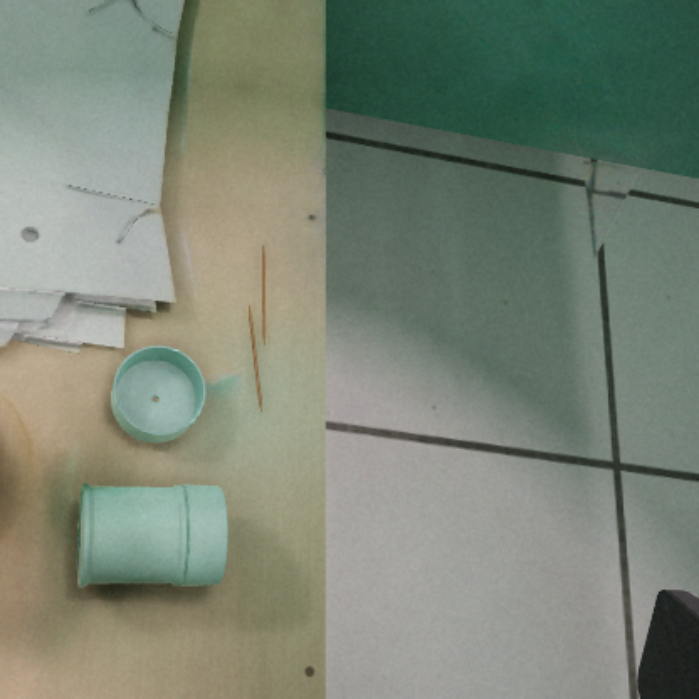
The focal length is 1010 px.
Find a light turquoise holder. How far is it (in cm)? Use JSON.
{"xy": [187, 541], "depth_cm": 47.3}
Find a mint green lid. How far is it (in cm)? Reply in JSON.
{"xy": [157, 424], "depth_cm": 53.7}
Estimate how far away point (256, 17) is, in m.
0.656
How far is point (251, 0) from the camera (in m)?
0.660
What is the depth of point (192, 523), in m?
0.475
